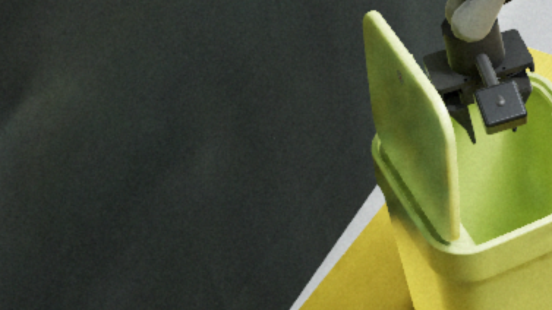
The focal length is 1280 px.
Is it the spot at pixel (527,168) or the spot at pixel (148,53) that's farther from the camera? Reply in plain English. The spot at pixel (148,53) sits farther back.
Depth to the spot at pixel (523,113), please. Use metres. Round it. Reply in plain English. Roughly 1.2 metres.
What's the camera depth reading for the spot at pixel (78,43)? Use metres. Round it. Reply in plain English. Close to 1.8 metres.
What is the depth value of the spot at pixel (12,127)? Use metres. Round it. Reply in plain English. I'd estimate 1.7 metres.
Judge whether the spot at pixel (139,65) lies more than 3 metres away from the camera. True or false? False
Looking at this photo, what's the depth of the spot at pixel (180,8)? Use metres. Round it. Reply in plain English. Maybe 1.9 metres.
